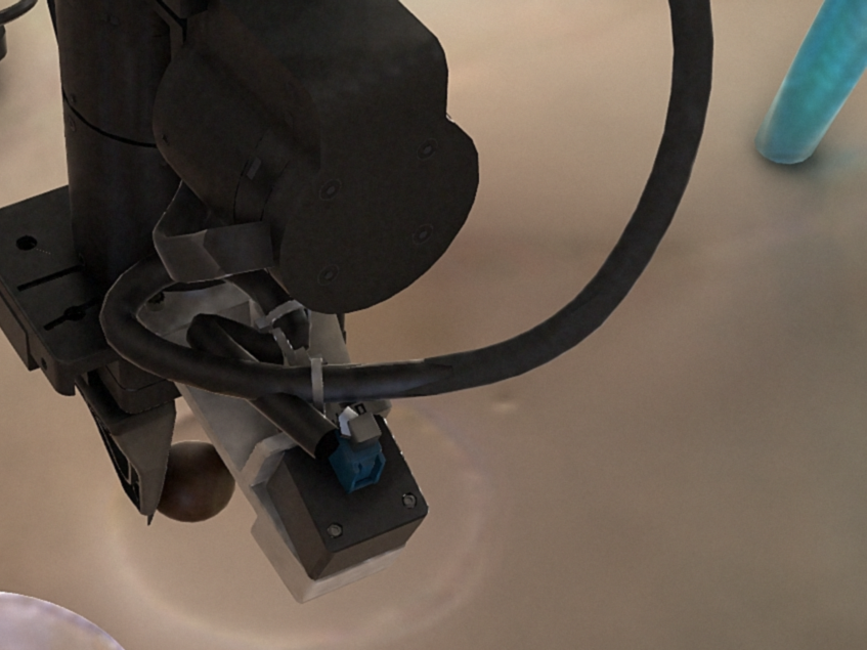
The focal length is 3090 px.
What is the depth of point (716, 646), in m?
1.002
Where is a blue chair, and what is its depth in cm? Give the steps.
Pixel: (802, 117)
Endpoints: (790, 66), (849, 95)
Apparent size = √((849 − 790)² + (95 − 66)²) = 66 px
Actual size ≈ 2.4 cm
Depth = focal length × actual size / apparent size = 3090 × 2.4 / 66 = 112.4 cm
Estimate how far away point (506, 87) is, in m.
1.201
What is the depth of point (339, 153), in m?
0.704
